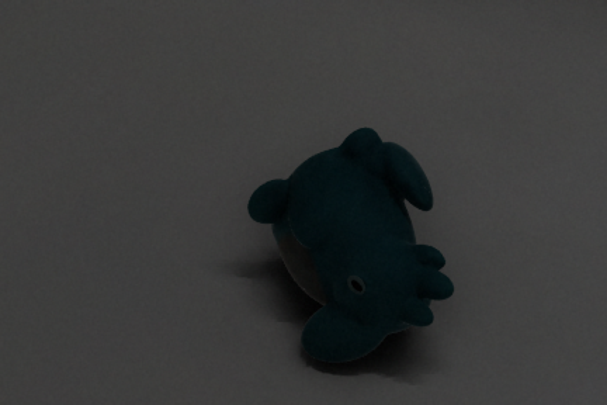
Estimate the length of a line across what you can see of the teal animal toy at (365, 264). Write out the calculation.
Real size: about 7.0 cm
Opposite edges: (320, 152), (393, 332)
Size in pixels = sqrt((393 - 320)^2 + (332 - 152)^2) = 194 px
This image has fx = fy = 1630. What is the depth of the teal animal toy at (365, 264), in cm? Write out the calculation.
Depth = focal length * real size / size in pixels = 1630 * 7.0 / 194 = 58.8 cm
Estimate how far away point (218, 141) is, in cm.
64.3
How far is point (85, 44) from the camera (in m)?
0.681
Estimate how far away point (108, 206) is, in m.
0.618
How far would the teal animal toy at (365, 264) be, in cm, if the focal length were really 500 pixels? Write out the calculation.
Depth = focal length * real size / size in pixels = 500 * 7.0 / 194 = 18.0 cm
